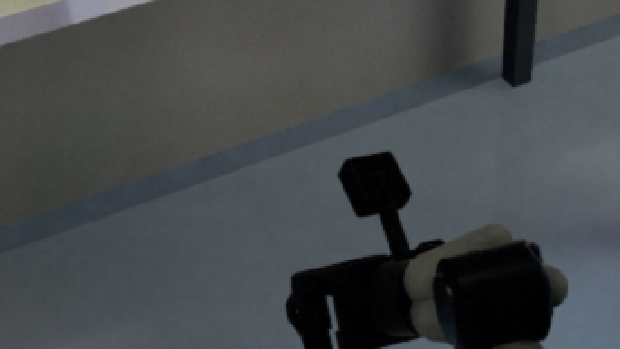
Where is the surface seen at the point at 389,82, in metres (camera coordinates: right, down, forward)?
(0.140, -0.162, 1.952)

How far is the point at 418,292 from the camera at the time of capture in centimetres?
77.0

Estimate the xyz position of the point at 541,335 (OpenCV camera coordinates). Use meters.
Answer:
(0.142, 0.099, 0.683)

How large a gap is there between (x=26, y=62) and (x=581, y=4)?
3.348 feet

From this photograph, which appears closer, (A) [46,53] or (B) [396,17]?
(A) [46,53]

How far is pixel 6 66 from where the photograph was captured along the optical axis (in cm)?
160.6

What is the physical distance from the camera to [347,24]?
183.5cm

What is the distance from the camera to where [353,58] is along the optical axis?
1.88m

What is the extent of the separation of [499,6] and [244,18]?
493 millimetres

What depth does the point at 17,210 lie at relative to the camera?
5.786 ft

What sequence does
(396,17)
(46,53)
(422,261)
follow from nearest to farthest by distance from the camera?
1. (422,261)
2. (46,53)
3. (396,17)

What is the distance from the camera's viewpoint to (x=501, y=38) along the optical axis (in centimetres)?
201.0

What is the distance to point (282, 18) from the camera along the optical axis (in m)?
1.77

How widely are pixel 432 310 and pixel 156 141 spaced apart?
3.609 feet

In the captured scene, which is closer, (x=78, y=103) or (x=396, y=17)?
(x=78, y=103)

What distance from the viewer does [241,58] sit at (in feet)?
5.84

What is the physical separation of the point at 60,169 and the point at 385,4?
593 millimetres

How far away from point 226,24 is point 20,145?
0.36m

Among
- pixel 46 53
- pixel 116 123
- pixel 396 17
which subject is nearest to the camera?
pixel 46 53

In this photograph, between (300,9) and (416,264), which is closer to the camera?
(416,264)

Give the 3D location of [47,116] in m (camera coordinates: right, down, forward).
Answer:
(-0.396, -0.087, 1.687)

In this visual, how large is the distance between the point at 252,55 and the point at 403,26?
28.0 centimetres

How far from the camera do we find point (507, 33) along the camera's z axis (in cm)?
190.5
